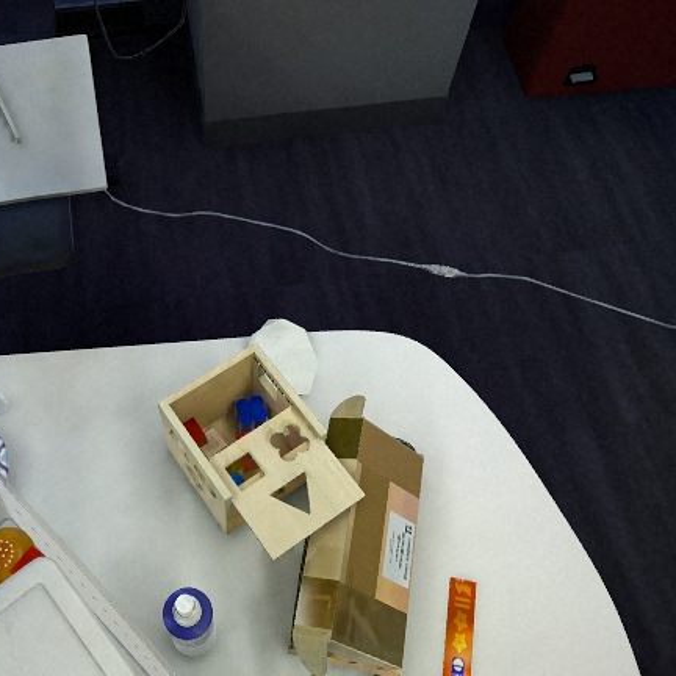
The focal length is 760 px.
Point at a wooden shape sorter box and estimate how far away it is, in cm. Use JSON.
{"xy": [287, 438], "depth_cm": 98.3}
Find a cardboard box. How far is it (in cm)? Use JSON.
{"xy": [337, 578], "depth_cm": 79.8}
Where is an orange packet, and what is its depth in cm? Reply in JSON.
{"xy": [465, 609], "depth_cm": 89.9}
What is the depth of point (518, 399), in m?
1.85
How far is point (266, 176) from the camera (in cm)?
219.2
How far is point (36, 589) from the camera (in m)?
0.79
